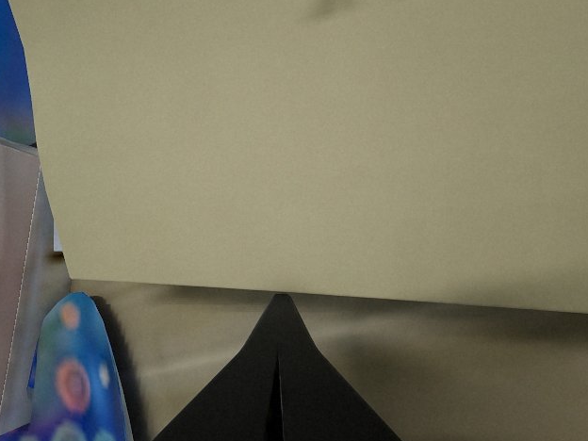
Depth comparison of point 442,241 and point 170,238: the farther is point 170,238.
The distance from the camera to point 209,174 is 0.112 m.
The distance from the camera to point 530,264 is 0.080 m.
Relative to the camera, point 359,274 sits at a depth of 0.098 m.
